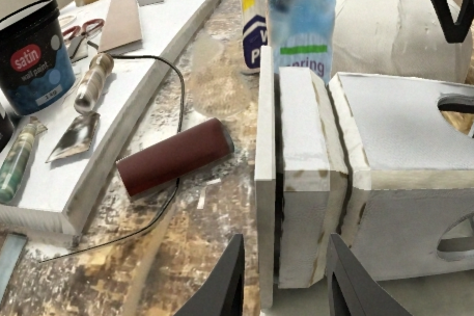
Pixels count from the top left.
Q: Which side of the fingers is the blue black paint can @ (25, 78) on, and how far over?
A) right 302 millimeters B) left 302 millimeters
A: B
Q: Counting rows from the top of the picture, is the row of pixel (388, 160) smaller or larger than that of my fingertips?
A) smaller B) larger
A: A
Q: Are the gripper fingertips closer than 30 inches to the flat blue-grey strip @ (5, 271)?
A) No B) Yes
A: B
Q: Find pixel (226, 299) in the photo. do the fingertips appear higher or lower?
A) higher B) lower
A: A
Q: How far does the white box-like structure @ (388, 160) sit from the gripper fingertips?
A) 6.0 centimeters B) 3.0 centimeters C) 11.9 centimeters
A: A
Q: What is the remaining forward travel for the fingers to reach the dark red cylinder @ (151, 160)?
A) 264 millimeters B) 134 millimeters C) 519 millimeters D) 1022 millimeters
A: B
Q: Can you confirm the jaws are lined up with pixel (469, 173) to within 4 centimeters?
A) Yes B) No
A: B
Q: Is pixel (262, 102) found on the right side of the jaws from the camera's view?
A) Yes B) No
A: B
